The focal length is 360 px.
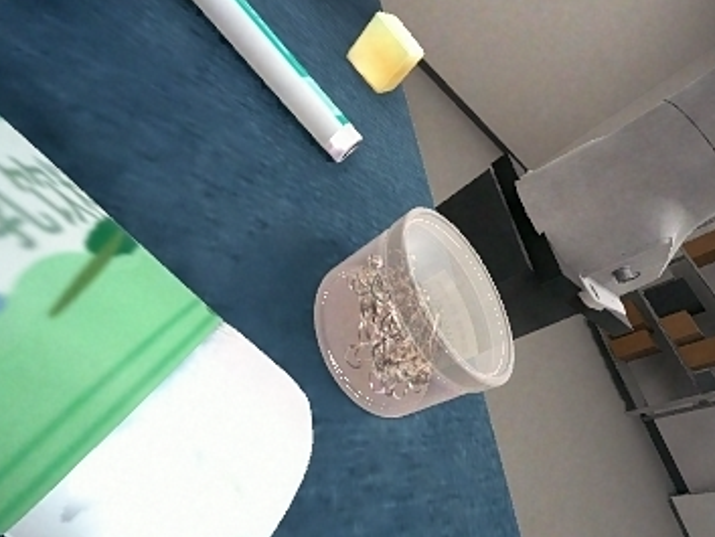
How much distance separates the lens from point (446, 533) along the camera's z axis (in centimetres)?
11.1

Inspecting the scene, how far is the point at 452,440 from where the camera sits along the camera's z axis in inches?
5.22

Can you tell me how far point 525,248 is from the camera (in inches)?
13.10

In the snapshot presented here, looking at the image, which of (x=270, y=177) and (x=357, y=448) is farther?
(x=270, y=177)

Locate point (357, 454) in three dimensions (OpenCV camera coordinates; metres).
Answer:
(0.001, 0.053, 0.104)

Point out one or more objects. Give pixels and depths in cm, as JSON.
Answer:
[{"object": "yellow cube", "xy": [373, 47], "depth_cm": 23.7}, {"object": "white teal marker", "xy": [223, 5], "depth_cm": 14.9}]

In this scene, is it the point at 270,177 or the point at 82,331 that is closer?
the point at 82,331

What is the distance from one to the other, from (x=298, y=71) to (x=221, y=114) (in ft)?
0.140

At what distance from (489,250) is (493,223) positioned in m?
0.030

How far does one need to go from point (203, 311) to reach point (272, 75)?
132mm

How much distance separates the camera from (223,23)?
15.3 centimetres

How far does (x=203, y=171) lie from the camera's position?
11.7 cm

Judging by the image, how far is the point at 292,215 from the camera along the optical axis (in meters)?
0.134

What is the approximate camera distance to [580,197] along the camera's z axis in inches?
12.17

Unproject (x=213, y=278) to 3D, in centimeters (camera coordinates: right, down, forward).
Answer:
(-3.8, 0.2, 10.2)

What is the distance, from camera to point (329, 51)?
23.3cm

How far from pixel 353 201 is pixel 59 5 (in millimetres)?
112
